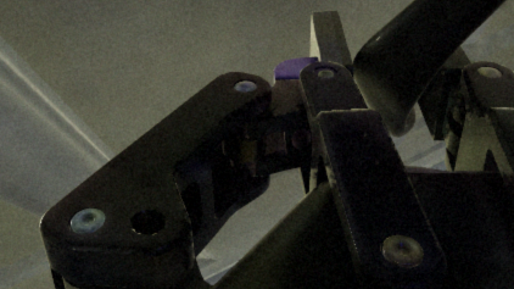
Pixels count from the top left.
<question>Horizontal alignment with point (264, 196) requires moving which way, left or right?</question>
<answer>Left.</answer>
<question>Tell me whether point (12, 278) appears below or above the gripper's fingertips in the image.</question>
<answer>Below.</answer>
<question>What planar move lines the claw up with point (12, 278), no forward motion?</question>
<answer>Left 19.0 cm; down 20.6 cm.</answer>
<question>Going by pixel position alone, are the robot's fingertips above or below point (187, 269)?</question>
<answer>Above.</answer>
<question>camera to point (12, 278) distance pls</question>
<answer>About 34.8 cm.</answer>
